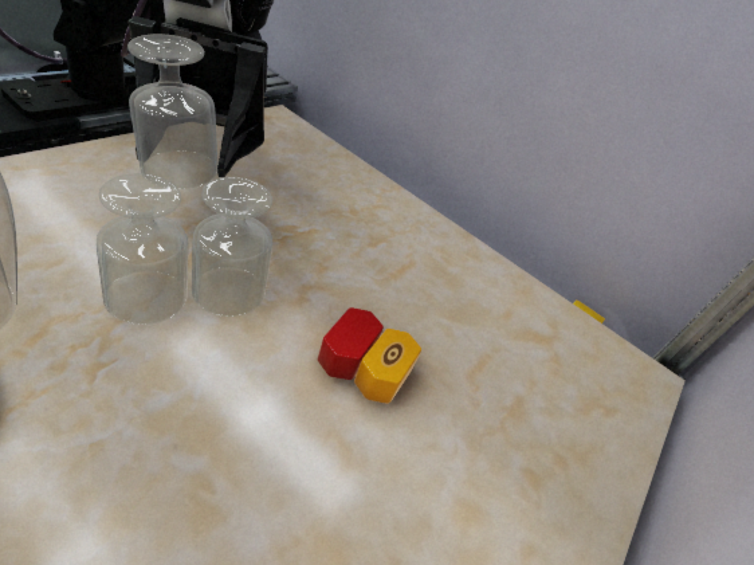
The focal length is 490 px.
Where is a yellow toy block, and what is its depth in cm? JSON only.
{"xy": [376, 364], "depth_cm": 42.1}
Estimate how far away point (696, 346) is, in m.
0.583
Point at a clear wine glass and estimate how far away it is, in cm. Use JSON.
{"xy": [172, 144], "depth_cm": 41.4}
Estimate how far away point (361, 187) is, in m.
0.686
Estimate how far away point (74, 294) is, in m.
0.426
